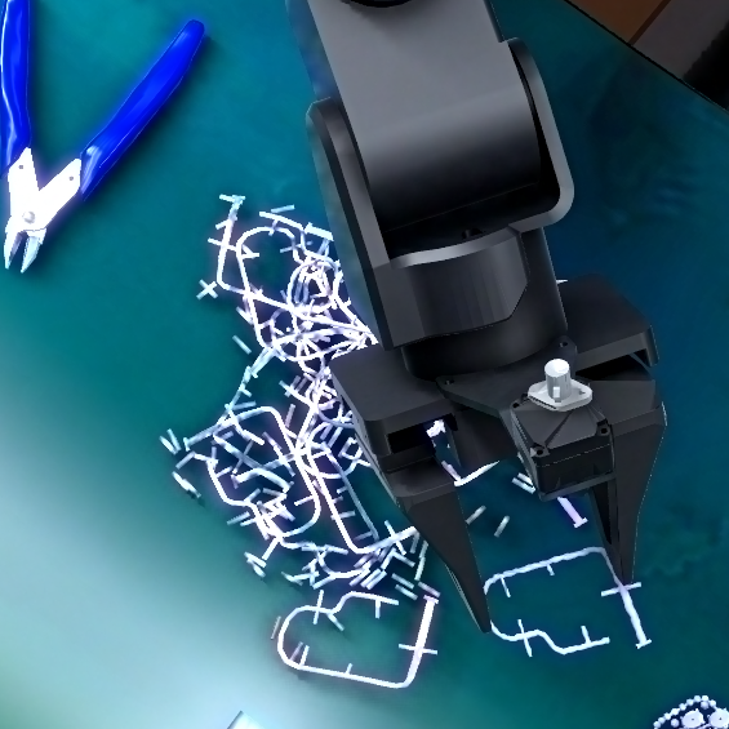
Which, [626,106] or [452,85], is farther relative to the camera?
[626,106]

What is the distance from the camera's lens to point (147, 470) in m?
1.091

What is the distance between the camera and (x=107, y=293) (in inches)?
43.89

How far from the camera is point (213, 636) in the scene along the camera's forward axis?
3.509 ft

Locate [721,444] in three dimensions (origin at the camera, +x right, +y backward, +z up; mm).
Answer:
(137, -1095, -30)

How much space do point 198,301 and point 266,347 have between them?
0.039 m

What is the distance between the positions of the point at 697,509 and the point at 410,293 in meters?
0.207

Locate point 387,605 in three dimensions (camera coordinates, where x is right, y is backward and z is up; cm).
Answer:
(0.9, -107.4, -9.1)

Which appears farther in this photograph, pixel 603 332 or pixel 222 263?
pixel 222 263

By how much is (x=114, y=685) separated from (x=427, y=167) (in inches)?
10.27

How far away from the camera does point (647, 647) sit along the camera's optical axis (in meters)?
1.069

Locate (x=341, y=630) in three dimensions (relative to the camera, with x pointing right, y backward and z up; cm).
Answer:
(-0.9, -106.5, -9.9)

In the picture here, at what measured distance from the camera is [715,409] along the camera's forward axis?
1.099 metres

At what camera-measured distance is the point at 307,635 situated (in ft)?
3.510

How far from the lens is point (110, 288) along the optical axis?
43.92 inches

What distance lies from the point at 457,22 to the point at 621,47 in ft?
0.796

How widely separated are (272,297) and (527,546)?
0.140 m

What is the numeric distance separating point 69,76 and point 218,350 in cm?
13.3

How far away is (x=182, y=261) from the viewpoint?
111.9 cm

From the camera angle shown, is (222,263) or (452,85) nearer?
(452,85)

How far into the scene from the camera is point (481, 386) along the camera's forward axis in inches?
36.75
